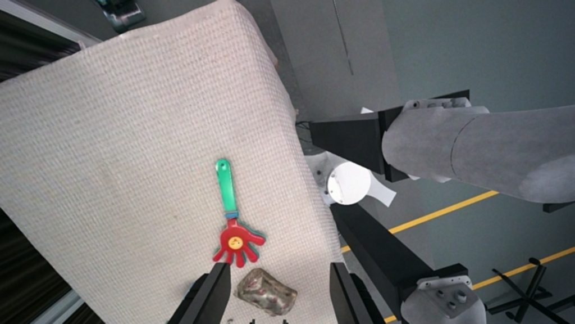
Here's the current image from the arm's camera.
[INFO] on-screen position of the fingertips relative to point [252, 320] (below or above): above
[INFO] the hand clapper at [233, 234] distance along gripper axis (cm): 29
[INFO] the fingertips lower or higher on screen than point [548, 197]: lower
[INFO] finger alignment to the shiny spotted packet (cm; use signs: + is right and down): -6, 29
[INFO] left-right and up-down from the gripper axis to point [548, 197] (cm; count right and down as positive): 29, -2
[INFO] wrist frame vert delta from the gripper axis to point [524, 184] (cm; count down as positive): -3
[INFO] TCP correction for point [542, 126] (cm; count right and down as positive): 27, -9
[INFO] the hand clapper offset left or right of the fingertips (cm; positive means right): -12
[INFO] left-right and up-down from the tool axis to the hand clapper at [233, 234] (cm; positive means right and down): -12, 14
